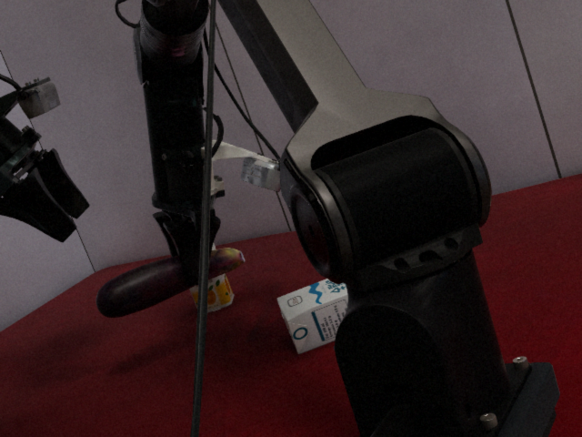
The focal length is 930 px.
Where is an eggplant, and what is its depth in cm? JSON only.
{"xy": [123, 288], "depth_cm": 94.3}
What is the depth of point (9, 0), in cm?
147.1
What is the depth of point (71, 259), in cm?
156.9
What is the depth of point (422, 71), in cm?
118.6
